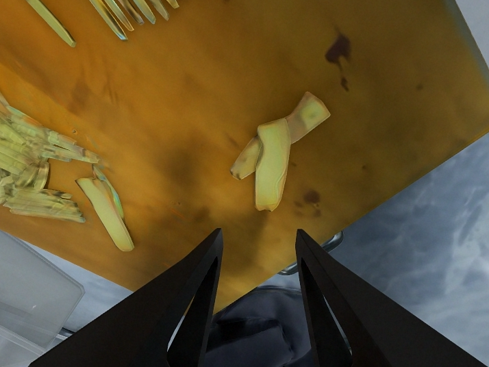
Does the robot need to move its hand up or down, as its camera sees things, to point at the cut vegetable strip at pixel (145, 10)?
Up.
How far left or right, up or down, and forward or back must the fingertips move to reach the yellow food slice at pixel (276, 153)? Roughly is fine.
1 cm to the right, 4 cm up, 4 cm forward.
how much sideways and how much vertical for the gripper to target the spot at (246, 305)
Roughly is fine.
2 cm to the left, 16 cm down.
From the tips of the fingers, how far forward along the approach axis is the spot at (246, 305)? Roughly is fine.
5 cm.
